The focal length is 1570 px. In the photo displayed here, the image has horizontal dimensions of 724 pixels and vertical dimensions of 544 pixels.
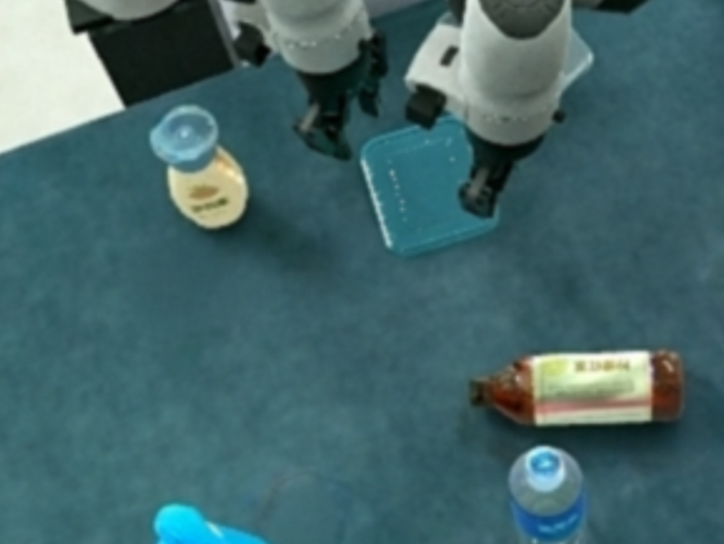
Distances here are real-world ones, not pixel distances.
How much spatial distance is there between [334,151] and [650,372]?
0.402m

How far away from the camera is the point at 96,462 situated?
5.025 feet

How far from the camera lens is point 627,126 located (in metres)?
1.613

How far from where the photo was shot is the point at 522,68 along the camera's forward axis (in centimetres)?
123.7

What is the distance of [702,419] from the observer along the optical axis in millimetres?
1458

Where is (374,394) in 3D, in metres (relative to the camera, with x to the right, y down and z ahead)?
(0.012, 0.119, 1.520)

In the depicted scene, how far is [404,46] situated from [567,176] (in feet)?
0.795

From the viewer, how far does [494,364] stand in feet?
4.971

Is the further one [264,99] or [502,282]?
[264,99]

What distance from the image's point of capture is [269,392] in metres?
1.538

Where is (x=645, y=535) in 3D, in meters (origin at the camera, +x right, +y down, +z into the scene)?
(0.258, 0.240, 1.417)

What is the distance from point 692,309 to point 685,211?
4.26 inches

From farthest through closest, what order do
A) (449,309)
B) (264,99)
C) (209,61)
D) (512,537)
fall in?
(209,61) > (264,99) > (449,309) > (512,537)

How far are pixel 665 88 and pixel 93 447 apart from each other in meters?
0.687

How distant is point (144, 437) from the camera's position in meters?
1.536

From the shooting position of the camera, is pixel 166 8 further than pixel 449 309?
Yes

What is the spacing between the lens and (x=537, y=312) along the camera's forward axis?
1.534m

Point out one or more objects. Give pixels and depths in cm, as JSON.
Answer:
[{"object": "clear water bottle", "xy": [542, 527], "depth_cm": 128.9}, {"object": "cream sauce bottle", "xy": [219, 181], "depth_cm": 155.9}, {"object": "brown bottle", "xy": [572, 377], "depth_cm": 143.2}]
